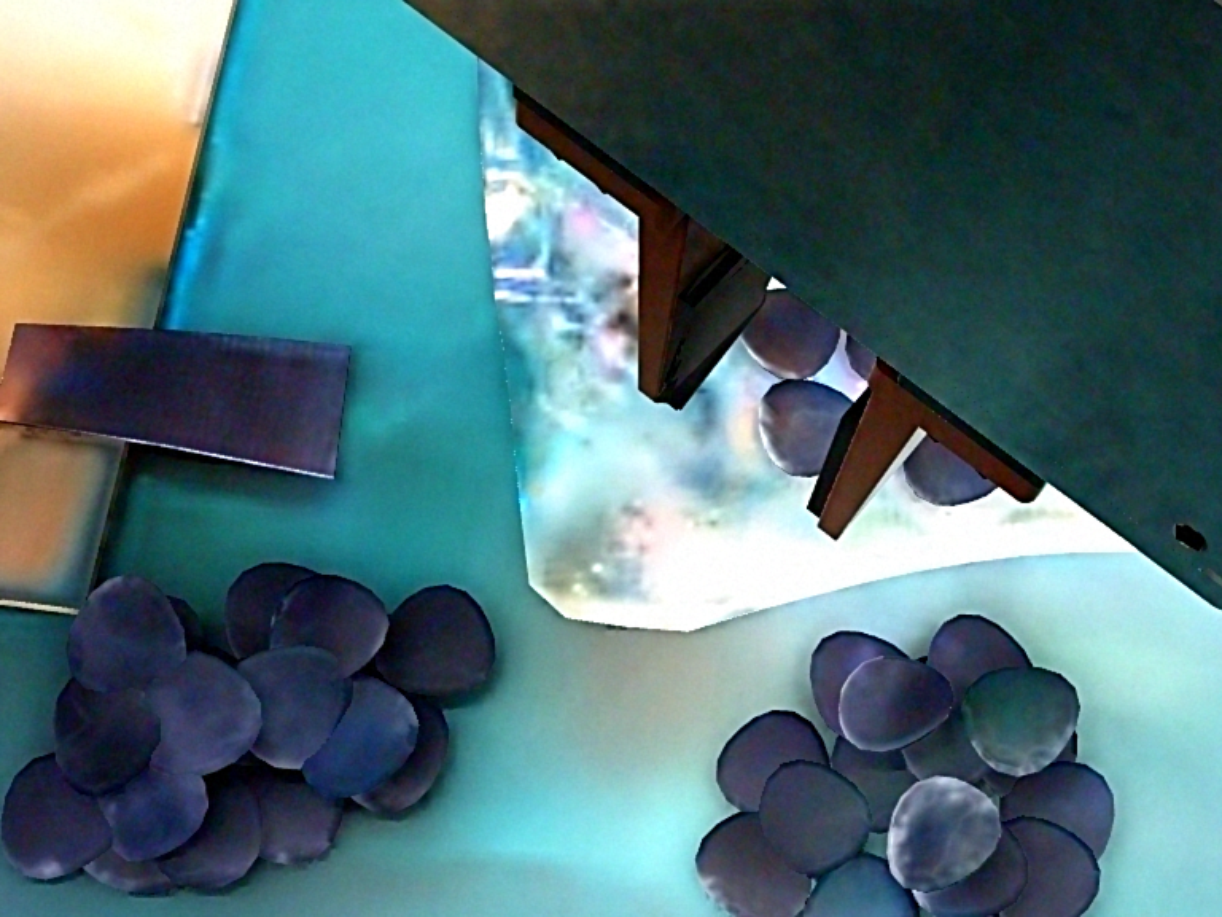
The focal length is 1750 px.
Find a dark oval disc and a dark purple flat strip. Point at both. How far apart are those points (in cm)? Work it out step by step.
Dark oval disc: pixel (934, 763), depth ≈ 30.1 cm
Dark purple flat strip: pixel (143, 400), depth ≈ 30.7 cm
Gap in the image plane ≈ 15.1 cm
Depth gap = 30.7 − 30.1 = 0.6 cm
Straight-line distance = √(gap in the image plane² + depth gap²) = √(15.1² + 0.6²) = 15.1 cm
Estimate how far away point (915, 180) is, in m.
0.19
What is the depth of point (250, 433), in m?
0.31
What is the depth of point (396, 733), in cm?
28.2
